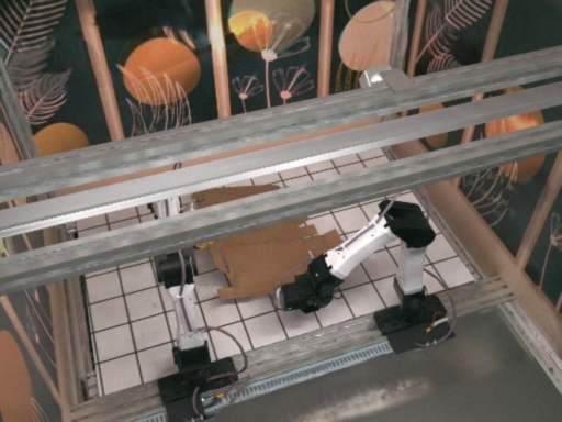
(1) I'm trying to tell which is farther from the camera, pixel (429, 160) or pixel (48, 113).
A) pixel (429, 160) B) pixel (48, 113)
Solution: B
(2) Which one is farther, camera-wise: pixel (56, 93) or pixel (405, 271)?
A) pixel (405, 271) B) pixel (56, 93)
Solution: B
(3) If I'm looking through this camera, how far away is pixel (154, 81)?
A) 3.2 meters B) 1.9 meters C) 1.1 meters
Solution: B
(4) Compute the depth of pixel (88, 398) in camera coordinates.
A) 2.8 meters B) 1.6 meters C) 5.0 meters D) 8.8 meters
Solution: B
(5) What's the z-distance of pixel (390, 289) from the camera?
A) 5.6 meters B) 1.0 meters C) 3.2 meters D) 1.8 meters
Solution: D
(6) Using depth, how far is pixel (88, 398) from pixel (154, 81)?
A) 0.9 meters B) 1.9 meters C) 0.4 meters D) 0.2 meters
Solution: A
